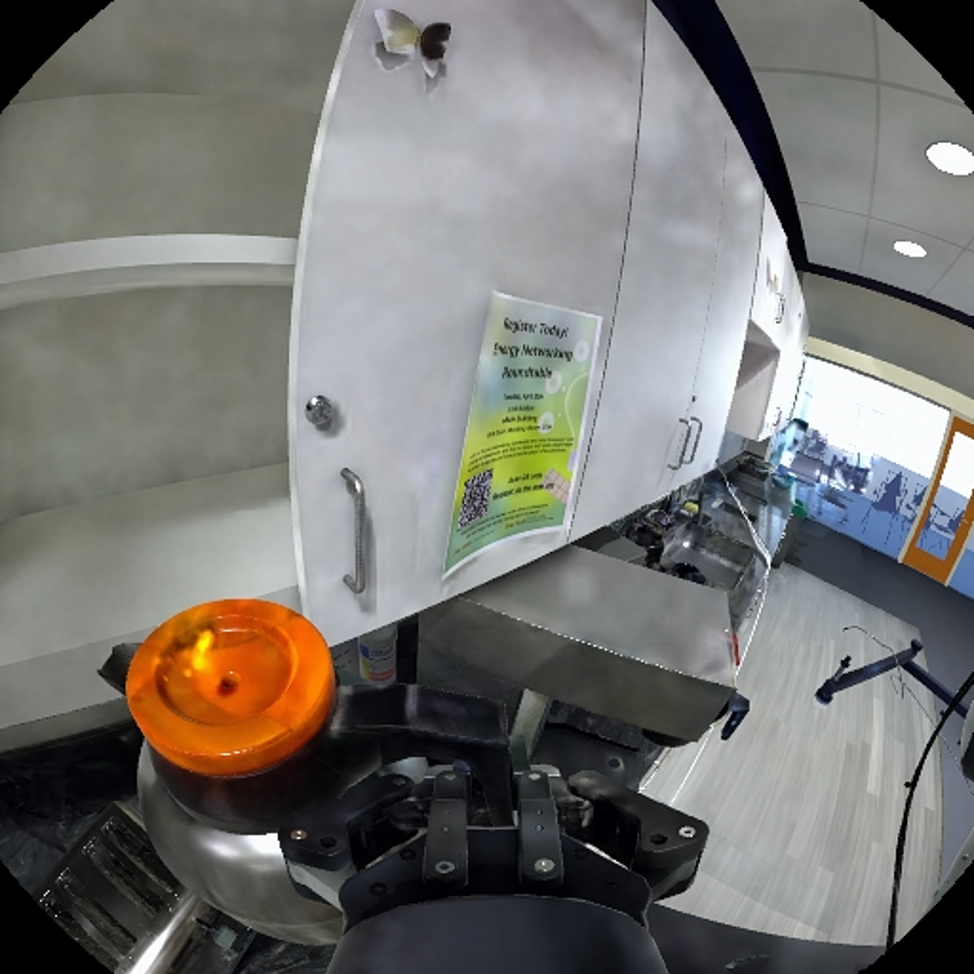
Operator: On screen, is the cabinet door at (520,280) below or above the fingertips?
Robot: above
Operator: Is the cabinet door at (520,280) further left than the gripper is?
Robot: no
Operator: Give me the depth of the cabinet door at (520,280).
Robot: 14.6 inches
